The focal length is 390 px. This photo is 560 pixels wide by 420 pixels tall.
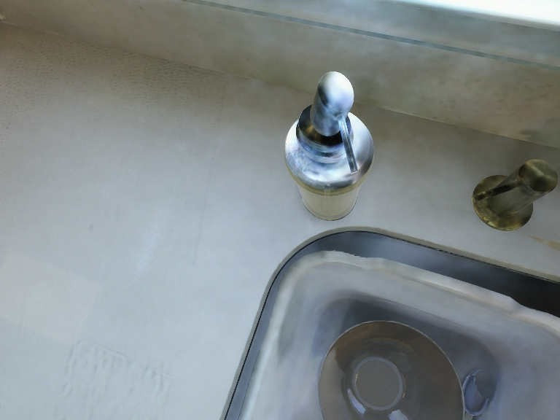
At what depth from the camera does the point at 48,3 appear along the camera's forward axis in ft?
1.448

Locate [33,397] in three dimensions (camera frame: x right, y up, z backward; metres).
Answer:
(-0.240, -0.182, -0.380)

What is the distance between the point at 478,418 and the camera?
0.508 metres

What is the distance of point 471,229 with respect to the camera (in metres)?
0.369

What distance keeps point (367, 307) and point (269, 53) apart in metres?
0.368

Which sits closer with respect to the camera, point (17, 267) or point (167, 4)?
point (167, 4)

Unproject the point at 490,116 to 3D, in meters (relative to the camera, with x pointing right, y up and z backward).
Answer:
(0.198, 0.088, -0.368)

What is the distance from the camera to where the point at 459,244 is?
0.367 m

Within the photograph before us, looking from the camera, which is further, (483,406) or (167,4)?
(483,406)

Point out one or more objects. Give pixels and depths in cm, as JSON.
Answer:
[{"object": "soap dispenser", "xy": [310, 149], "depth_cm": 26.2}, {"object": "bowl", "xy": [439, 386], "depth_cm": 48.3}]

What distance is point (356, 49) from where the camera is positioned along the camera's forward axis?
0.344m

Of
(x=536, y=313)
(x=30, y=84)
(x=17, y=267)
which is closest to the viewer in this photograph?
(x=536, y=313)

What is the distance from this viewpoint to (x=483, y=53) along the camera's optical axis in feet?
0.998

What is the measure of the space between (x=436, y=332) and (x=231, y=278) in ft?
1.059

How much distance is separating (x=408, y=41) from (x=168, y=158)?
10.55 inches

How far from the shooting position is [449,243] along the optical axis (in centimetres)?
36.8

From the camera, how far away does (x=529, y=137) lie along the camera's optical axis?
14.90 inches

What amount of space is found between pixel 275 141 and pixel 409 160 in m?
0.140
